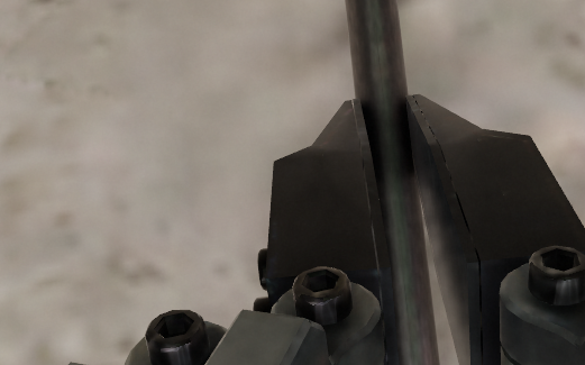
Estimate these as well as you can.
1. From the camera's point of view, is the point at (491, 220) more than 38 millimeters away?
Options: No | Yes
Yes
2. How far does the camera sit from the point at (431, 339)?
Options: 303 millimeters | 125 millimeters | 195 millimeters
125 millimeters
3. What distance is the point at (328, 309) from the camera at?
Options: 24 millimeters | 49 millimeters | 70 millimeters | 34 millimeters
70 millimeters
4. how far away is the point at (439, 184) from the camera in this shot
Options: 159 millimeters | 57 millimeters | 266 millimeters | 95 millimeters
95 millimeters
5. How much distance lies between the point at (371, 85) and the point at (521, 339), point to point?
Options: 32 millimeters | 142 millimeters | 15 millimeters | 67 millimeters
67 millimeters
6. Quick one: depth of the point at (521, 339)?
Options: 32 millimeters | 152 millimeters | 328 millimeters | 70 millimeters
70 millimeters
